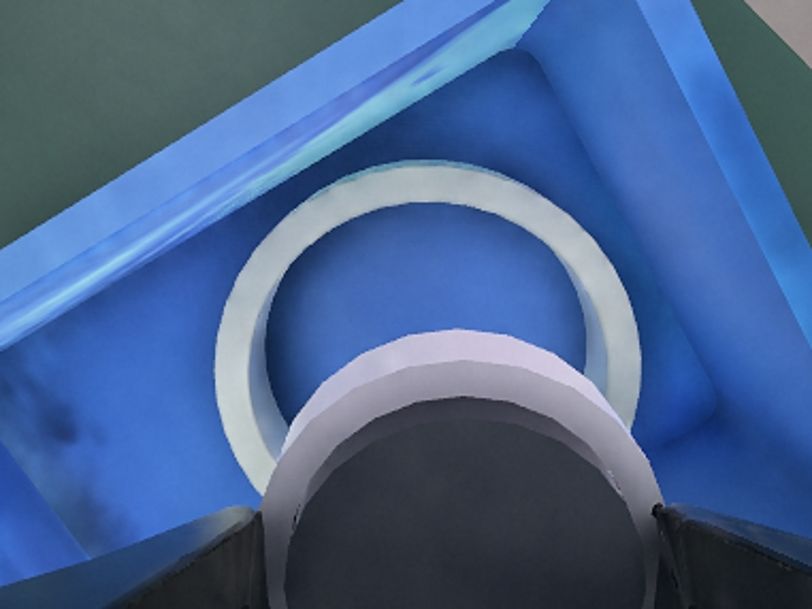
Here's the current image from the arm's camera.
Distance the end effector must still advance to draw level with the tape roll @ 380,184 (m)? -> 0.058 m.
Going by the picture from the wrist, should the gripper shift up or shift down to point at the tape roll @ 380,184? -> Up.
Would you need to slide right to line up with the tape roll @ 380,184? -> No.
